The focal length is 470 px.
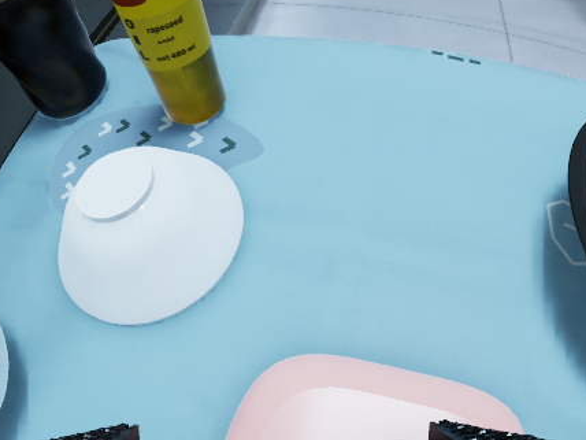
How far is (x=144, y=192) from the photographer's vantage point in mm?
204

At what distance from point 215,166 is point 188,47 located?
0.069 meters

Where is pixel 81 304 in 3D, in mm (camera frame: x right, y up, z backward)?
(-109, -43, -221)

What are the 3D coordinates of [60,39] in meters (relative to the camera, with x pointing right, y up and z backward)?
(-0.147, 0.120, -0.260)

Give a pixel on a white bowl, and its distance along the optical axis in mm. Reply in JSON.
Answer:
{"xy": [170, 207], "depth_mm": 209}

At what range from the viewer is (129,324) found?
21.5 centimetres

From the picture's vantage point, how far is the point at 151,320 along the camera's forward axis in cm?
21.4

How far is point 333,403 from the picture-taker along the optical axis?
6.35 inches

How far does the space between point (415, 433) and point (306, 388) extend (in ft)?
0.146

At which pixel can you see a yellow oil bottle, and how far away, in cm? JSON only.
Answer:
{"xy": [164, 10], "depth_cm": 21.4}

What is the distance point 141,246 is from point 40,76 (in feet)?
0.536

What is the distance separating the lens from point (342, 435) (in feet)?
0.507

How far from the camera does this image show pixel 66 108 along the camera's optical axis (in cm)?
29.8

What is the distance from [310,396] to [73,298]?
5.48 inches

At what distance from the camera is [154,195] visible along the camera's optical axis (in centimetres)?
20.8

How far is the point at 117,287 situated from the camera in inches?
8.16

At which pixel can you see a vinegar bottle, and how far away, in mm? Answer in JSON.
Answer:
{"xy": [60, 82], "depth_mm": 282}
